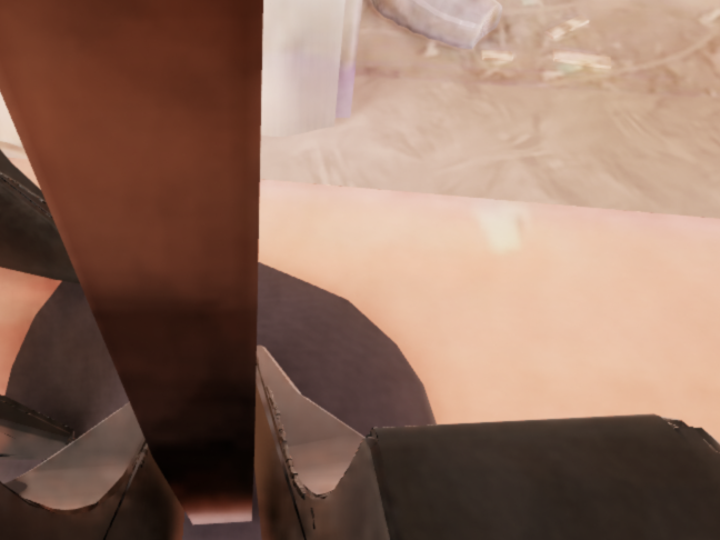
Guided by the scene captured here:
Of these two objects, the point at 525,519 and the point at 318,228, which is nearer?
the point at 525,519

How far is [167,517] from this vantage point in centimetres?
10.9

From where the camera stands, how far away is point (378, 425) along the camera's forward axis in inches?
6.62

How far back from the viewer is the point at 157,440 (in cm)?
8.0

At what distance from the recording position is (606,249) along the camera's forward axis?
0.21 metres

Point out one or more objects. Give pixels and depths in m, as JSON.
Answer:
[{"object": "plastic bottle", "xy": [445, 0], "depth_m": 0.480}]

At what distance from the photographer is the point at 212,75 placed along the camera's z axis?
0.106 ft

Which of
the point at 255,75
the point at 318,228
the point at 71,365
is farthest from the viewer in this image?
the point at 318,228

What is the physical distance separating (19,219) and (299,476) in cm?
11.5

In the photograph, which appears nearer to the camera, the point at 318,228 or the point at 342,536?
the point at 342,536

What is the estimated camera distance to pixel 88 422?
16.0 cm

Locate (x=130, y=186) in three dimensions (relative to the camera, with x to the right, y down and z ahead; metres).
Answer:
(-0.014, -0.005, 0.039)

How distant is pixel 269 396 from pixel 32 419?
0.06 meters

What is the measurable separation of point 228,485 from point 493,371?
0.303 feet

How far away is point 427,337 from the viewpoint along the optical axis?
185 mm

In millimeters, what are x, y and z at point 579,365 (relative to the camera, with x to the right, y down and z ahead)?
(56, 24, 186)

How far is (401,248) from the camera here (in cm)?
20.1
